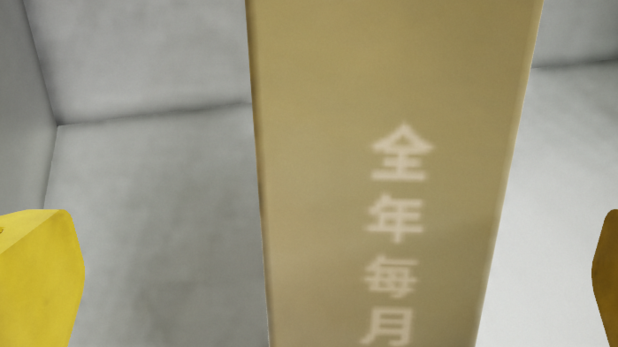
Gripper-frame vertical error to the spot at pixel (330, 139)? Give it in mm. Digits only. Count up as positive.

13

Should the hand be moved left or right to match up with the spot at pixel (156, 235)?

left

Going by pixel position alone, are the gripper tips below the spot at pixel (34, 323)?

no

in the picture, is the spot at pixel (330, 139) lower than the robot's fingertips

no

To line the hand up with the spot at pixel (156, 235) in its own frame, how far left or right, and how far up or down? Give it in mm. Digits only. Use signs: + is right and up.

-81, -145

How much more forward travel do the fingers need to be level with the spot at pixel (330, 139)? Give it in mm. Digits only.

7

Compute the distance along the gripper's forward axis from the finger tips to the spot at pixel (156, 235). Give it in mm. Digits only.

155

